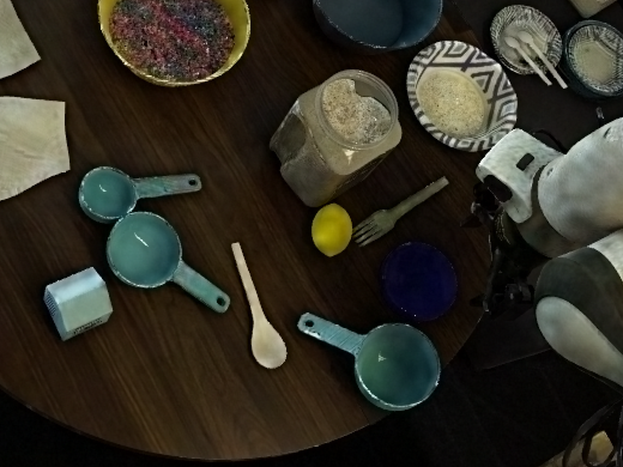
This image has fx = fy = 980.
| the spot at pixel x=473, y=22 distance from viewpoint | 84.1 in. |
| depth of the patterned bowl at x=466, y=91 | 49.8 in. |
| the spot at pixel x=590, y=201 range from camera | 33.0 in. |
